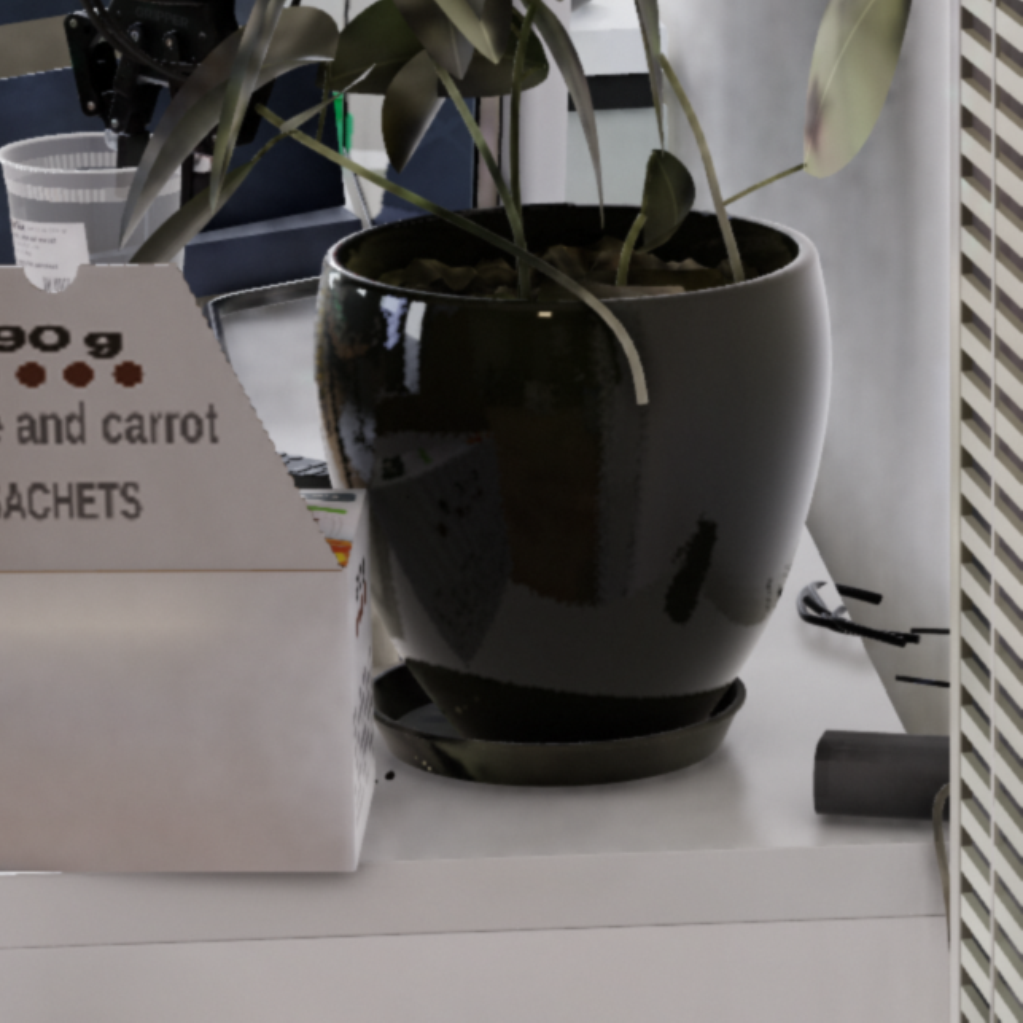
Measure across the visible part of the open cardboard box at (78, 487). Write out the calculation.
Physical span ~ 27.3 cm
Edges: (78, 264), (78, 871)
Span in pixels = 871 - 264 = 607 px
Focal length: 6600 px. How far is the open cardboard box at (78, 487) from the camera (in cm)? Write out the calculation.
Distance from the camera = focal length * physical span / span in pixels = 6600 * 27.3 / 607 = 296.8 cm
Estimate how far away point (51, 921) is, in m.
2.903
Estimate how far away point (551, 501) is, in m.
2.936
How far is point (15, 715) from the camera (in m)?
2.870
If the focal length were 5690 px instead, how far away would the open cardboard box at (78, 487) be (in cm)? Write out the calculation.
Distance from the camera = focal length * physical span / span in pixels = 5690 * 27.3 / 607 = 255.9 cm
